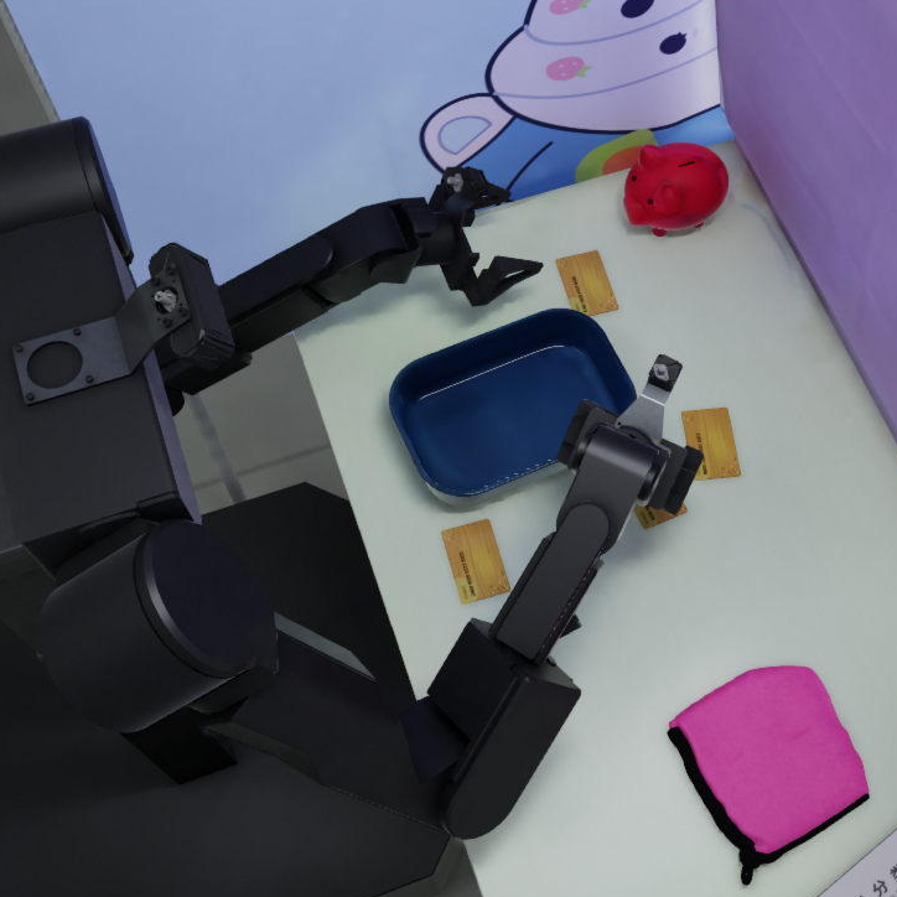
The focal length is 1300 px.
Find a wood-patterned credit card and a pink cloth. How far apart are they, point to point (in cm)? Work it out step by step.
Wood-patterned credit card: at (482, 581), depth: about 138.5 cm
Pink cloth: at (747, 771), depth: about 130.2 cm
Offset across the image: about 32.5 cm
Depth offset = 138.5 - 130.2 = 8.3 cm
Straight-line distance = sqrt(offset across the image^2 + depth offset^2) = sqrt(32.5^2 + 8.3^2) = 33.5 cm
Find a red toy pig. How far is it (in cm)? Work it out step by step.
Position in the image: (665, 200)
Opposite edges: (624, 189), (728, 189)
Size in pixels = 728 - 624 = 104 px
True size: about 12.4 cm
Depth = focal length * true size / size in pixels = 1300 * 12.4 / 104 = 155.0 cm
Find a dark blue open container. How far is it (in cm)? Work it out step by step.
Position in the image: (483, 413)
Opposite edges: (407, 448), (620, 360)
Size in pixels = sqrt((620 - 407)^2 + (448 - 360)^2) = 230 px
True size: about 25.6 cm
Depth = focal length * true size / size in pixels = 1300 * 25.6 / 230 = 144.7 cm
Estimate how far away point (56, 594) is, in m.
0.922
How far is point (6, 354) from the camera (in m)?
0.964
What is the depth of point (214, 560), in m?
0.943
